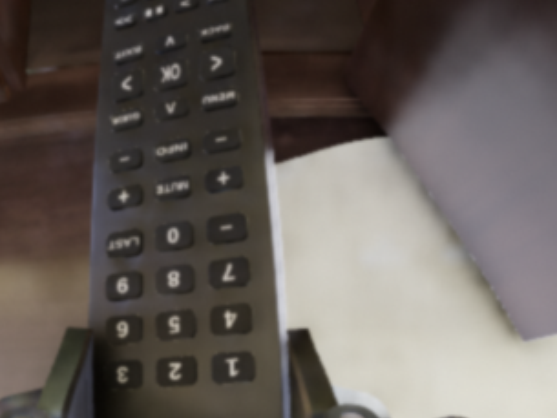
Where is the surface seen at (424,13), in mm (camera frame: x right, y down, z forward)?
(54, -71, 192)

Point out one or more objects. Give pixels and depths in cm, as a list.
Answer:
- black remote (185, 207): 13.7 cm

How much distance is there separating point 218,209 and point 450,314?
0.14 m

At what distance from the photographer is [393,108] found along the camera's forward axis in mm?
241

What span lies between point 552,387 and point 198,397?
19.3 cm

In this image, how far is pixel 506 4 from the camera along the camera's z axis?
0.16m

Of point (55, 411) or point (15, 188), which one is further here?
point (15, 188)

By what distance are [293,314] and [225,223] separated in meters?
0.10

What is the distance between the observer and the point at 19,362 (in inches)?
7.96

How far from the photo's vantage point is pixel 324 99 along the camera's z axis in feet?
0.85

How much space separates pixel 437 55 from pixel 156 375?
0.15m

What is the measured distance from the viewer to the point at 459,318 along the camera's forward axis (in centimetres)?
23.8

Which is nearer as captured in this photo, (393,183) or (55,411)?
(55,411)

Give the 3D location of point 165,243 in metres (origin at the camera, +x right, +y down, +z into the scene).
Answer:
(-0.027, 0.008, 0.133)

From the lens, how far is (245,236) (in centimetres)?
13.0

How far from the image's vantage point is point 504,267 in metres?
0.22

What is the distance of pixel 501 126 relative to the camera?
0.19m

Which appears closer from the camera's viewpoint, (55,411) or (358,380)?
(55,411)
